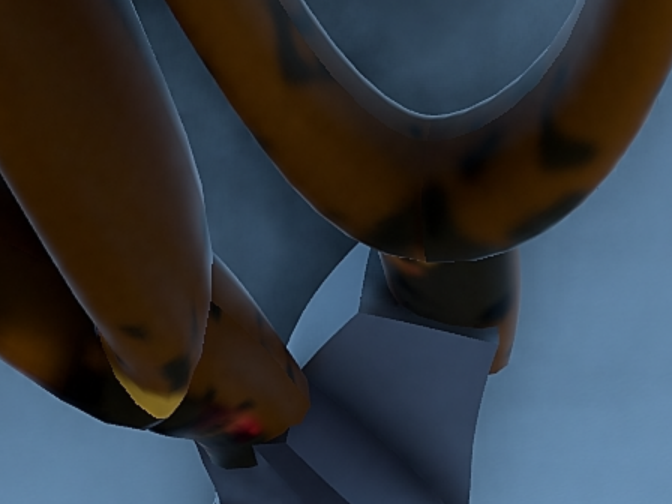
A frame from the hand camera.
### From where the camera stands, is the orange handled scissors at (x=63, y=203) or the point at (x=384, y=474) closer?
orange handled scissors at (x=63, y=203)

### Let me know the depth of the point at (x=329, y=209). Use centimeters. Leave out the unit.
7.5

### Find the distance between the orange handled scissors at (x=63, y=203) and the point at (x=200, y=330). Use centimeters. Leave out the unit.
1.9

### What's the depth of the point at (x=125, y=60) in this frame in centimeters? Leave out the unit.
6.4

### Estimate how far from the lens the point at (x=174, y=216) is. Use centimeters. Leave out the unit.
6.8

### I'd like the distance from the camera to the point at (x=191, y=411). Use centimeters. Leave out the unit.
7.9

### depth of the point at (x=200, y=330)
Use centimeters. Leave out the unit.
7.4

